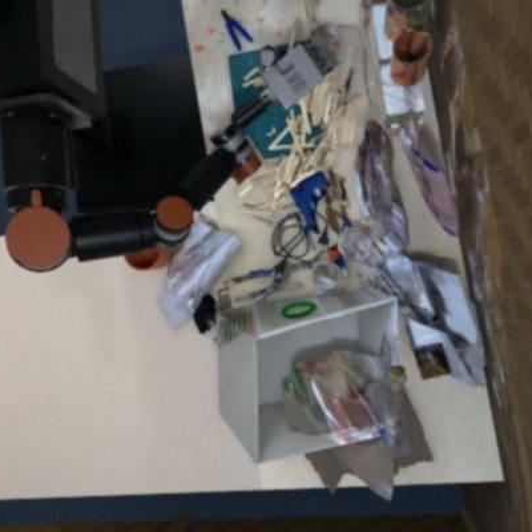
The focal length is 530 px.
- Give an estimate of the overall length of the clear plastic packaging @ [377, 172]. Give it in metres. Just the number.
= 0.30
- Depth reading at the orange pot @ [412, 45]? Give it in metres. Just the number.
= 1.16
